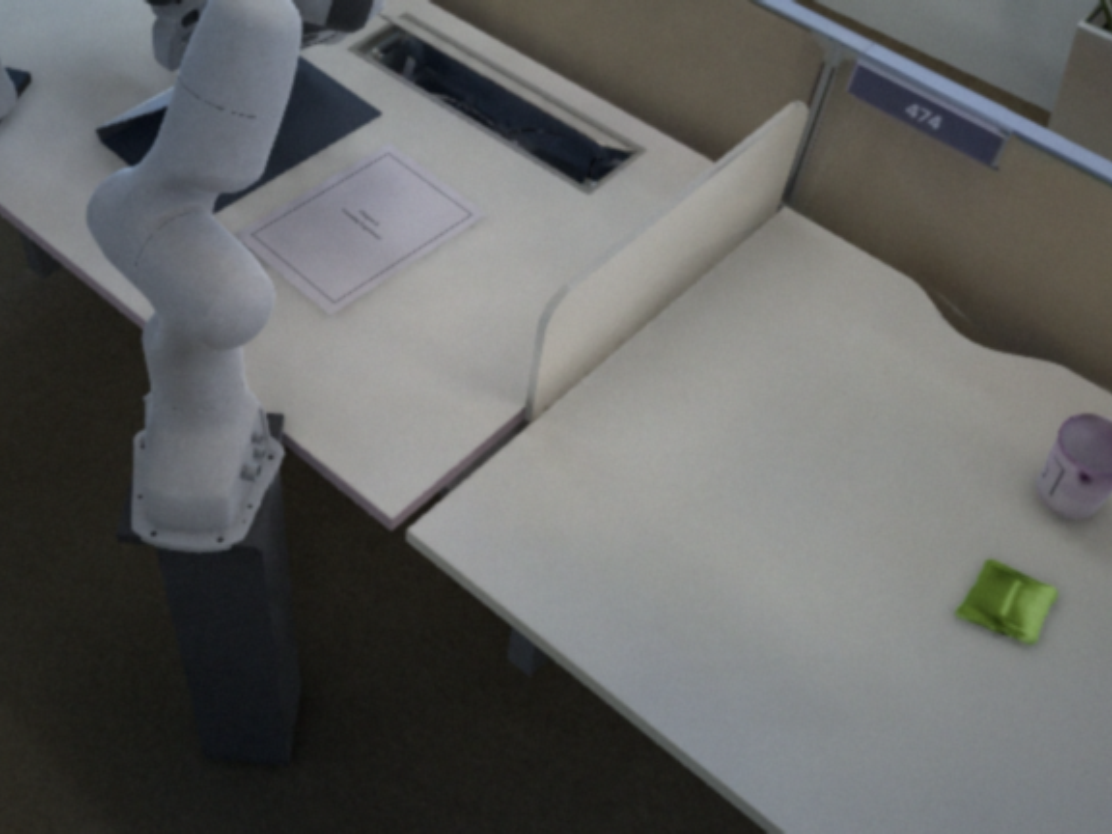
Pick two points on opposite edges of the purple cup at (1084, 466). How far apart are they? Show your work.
True size ≈ 12.6 cm
Opposite edges: (1063, 515), (1106, 417)
Size in the image = √((1106 - 1063)² + (515 - 417)²) = 107 px
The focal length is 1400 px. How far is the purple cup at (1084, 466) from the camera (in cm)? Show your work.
Depth = focal length × true size / size in the image = 1400 × 12.6 / 107 = 164.9 cm
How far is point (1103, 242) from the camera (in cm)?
172.6
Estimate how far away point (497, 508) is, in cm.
169.3
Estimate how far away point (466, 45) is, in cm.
227.0
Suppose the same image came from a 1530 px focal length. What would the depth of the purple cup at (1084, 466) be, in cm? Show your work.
Depth = focal length × true size / size in the image = 1530 × 12.6 / 107 = 180.2 cm
